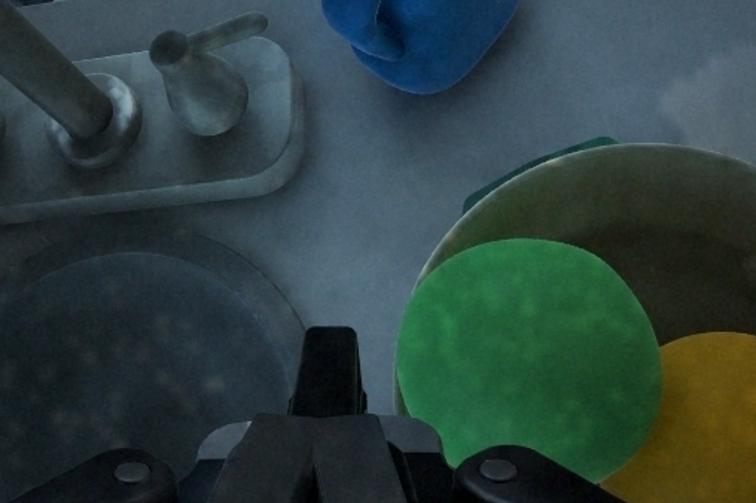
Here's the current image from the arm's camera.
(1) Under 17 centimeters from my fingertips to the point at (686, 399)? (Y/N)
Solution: Y.
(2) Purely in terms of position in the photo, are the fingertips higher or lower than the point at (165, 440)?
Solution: Higher.
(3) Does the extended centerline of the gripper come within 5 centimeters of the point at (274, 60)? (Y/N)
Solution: Y.
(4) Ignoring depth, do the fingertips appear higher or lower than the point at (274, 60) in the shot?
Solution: Lower.
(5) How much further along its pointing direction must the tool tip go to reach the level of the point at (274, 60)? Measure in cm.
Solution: 21 centimeters.
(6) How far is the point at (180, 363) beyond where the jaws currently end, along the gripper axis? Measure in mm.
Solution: 213 millimeters.
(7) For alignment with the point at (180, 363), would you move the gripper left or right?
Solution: Left.
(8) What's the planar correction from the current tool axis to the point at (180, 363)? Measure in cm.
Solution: Left 7 centimeters, down 12 centimeters.
